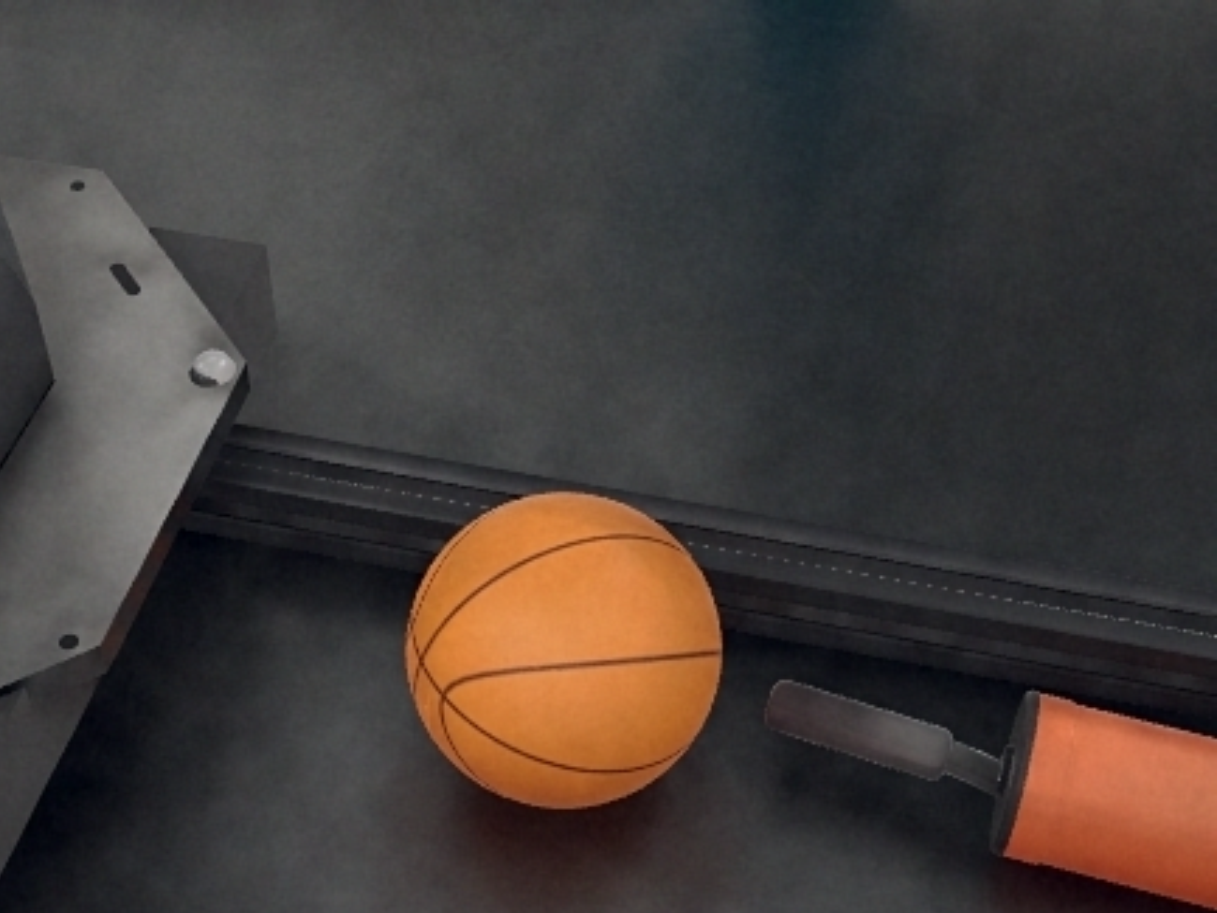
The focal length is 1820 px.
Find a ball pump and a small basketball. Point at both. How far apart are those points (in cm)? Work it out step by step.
Ball pump: pixel (1058, 776), depth ≈ 35.2 cm
Small basketball: pixel (608, 611), depth ≈ 34.3 cm
Difference in the image plane ≈ 9.3 cm
Depth difference = 35.2 − 34.3 = 0.9 cm
Straight-line distance = √(difference in the image plane² + depth difference²) = √(9.3² + 0.9²) = 9.3 cm
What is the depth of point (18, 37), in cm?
58.7
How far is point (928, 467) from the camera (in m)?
0.45
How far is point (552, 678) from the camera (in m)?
0.34
